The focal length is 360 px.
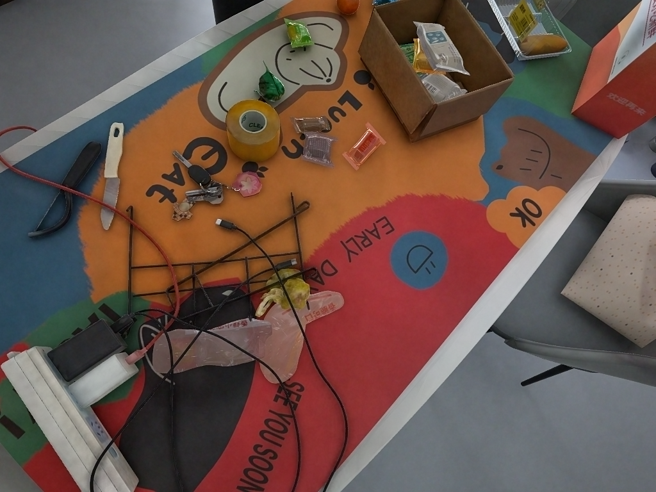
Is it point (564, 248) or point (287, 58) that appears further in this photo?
point (564, 248)

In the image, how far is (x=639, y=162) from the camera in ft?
5.37

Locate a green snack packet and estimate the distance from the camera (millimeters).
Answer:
(294, 27), 611 millimeters

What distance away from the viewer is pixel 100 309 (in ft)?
1.50

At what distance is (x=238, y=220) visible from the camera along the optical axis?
0.52 meters

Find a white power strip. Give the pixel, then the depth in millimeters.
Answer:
[71, 431], 364 millimeters

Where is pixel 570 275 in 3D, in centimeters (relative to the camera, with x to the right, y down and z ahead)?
(58.4, 7.2, 87.2)

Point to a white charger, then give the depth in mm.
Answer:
[96,378], 393 mm

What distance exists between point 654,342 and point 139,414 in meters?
1.04

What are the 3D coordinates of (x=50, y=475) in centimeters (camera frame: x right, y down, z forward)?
(-30.4, 25.2, 39.8)

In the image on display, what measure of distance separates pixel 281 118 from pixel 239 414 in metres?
0.43

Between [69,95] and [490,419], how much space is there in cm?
186.5

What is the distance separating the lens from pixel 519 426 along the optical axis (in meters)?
1.21

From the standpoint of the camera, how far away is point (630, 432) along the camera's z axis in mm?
1258

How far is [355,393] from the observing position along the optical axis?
0.47 metres

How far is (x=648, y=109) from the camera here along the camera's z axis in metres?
0.61

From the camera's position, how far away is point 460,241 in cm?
56.4

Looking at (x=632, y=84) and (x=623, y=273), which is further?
(x=623, y=273)

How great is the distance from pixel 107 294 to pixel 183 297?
0.306ft

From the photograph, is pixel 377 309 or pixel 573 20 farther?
pixel 573 20
